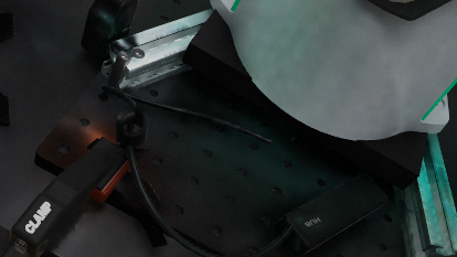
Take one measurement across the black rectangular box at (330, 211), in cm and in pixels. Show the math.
Real size ~ 2.6 cm
Edges: (320, 195), (342, 230)
Size in the image = sqrt((342 - 320)**2 + (230 - 195)**2) = 41 px
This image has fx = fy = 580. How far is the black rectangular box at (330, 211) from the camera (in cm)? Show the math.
Distance = focal length * real size / size in the image = 580 * 2.6 / 41 = 36.8 cm
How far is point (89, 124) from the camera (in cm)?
35.8
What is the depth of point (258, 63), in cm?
36.6
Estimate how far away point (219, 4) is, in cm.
39.8
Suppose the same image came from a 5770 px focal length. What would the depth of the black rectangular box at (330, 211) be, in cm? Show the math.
Distance = focal length * real size / size in the image = 5770 * 2.6 / 41 = 365.9 cm
